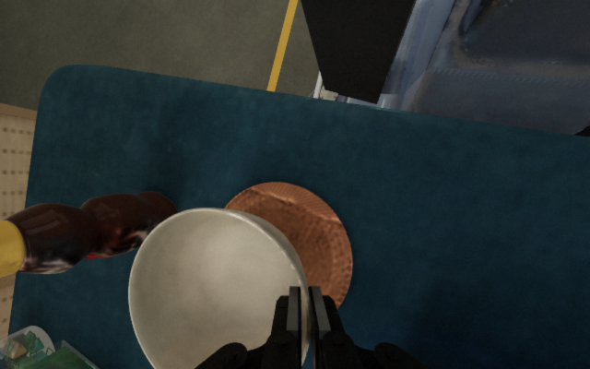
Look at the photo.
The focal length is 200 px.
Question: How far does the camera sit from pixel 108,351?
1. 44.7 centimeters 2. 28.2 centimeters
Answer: 2.

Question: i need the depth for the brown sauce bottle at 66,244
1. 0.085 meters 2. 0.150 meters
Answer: 2.

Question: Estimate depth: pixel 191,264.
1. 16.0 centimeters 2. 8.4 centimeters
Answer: 1.

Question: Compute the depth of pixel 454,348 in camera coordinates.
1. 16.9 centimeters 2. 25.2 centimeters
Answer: 1.

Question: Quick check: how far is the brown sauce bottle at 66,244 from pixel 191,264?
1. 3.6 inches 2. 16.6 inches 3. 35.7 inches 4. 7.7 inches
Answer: 1.

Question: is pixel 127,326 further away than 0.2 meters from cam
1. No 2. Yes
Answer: 2.

